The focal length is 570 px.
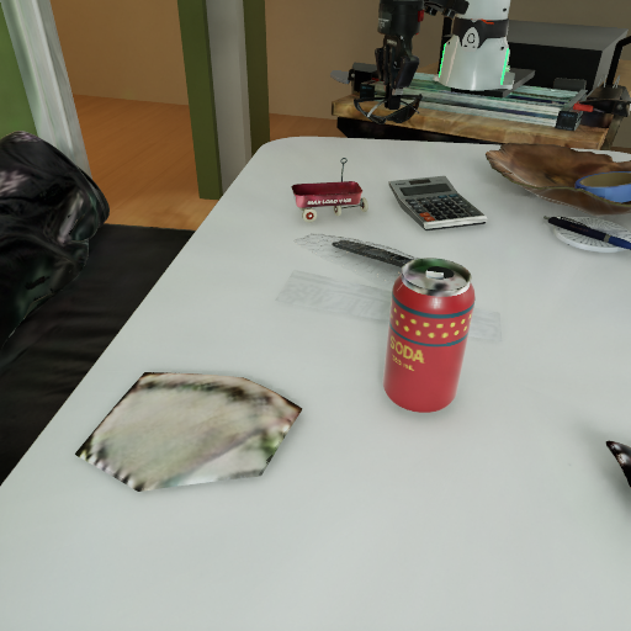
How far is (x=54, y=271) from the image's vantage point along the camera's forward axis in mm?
967

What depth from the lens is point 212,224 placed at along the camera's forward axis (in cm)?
81.6

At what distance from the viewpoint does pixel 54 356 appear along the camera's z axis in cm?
89.9

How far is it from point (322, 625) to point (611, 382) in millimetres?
351

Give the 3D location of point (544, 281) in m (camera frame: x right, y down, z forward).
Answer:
(0.275, -0.041, 0.682)

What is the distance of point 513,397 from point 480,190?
0.524 metres

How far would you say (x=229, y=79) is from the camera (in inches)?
101.36

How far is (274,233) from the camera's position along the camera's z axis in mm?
793

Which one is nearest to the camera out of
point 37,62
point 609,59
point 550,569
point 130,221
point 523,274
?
point 550,569

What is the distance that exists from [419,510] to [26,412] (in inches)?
24.29

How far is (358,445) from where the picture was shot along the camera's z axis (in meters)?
0.456

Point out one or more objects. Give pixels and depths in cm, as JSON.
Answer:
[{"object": "white round coaster", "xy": [578, 240], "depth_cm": 75.6}, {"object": "calculator", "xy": [428, 210], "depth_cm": 82.8}, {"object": "black cutlery", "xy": [381, 271], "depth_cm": 67.0}, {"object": "soda can", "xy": [440, 329], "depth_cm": 43.3}, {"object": "beige scrap", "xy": [228, 438], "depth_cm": 44.8}, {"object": "wooden dish", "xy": [556, 170], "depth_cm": 95.8}]

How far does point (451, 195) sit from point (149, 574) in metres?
0.695

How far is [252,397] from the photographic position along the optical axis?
0.482 metres

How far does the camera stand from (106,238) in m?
1.265

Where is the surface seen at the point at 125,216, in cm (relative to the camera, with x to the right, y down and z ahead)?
(-90.2, -47.0, 268.0)

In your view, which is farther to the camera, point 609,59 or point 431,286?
point 609,59

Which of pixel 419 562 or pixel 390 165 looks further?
pixel 390 165
